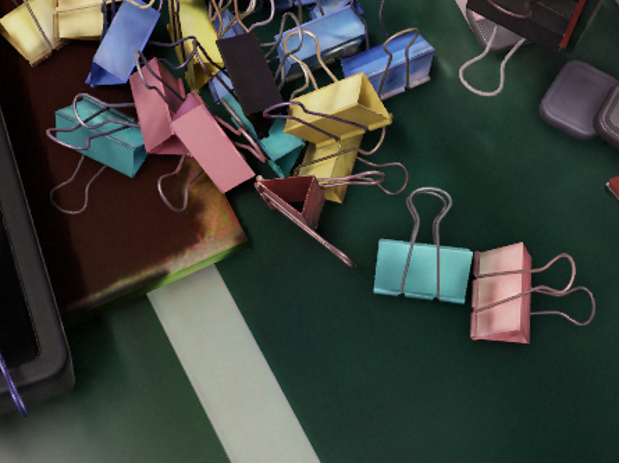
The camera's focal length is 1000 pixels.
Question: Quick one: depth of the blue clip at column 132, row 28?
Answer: 59.6cm

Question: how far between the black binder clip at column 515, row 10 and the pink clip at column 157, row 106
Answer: 20.7cm

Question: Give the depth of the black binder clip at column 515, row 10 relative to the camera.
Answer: 48.7cm

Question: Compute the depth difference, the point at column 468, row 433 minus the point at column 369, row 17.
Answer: -11.0cm

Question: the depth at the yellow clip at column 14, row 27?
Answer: 60.3cm

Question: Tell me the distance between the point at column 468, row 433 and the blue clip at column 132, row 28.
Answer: 30.3cm

